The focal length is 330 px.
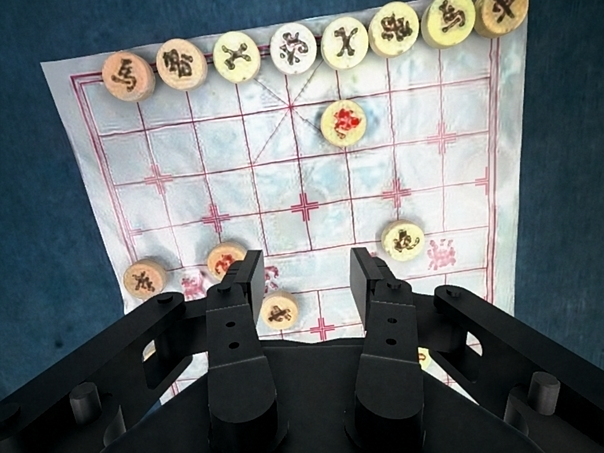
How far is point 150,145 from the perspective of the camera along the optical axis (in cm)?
19.5

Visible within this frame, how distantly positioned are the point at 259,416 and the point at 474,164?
0.20 m

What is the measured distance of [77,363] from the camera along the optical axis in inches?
3.15

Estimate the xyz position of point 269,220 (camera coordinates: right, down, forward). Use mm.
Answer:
(-21, -4, 210)

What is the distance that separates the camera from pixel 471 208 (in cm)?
20.9

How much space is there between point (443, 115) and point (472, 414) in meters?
0.17

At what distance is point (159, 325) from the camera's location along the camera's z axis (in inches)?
3.84

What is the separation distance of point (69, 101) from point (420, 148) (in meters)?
0.20

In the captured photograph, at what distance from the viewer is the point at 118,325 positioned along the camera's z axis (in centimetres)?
9.5

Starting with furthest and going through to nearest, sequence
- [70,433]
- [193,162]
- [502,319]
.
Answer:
[193,162], [502,319], [70,433]

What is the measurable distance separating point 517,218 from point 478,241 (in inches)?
1.09

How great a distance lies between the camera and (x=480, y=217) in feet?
0.69

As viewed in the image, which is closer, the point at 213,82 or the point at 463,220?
the point at 213,82

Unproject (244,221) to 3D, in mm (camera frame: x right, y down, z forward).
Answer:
(-37, -3, 210)

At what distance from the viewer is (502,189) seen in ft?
0.68

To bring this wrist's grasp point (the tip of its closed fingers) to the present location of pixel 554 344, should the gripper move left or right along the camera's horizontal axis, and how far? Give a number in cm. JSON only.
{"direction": "right", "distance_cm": 6.0}

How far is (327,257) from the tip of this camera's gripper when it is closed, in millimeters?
64

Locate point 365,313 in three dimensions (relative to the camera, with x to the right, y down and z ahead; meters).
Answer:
(0.024, 0.033, 0.126)

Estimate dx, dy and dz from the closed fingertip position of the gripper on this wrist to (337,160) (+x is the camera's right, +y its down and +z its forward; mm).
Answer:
(19, -61, 44)

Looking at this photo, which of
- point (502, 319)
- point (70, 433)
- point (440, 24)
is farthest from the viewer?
point (440, 24)

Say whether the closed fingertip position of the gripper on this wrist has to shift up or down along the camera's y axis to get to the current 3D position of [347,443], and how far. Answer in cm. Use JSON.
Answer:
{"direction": "down", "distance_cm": 1.8}

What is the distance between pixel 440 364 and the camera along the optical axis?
0.360 ft

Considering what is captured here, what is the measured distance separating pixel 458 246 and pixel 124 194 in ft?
0.70

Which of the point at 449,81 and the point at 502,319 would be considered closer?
the point at 502,319

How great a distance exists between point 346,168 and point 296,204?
38 millimetres

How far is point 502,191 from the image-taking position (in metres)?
0.21
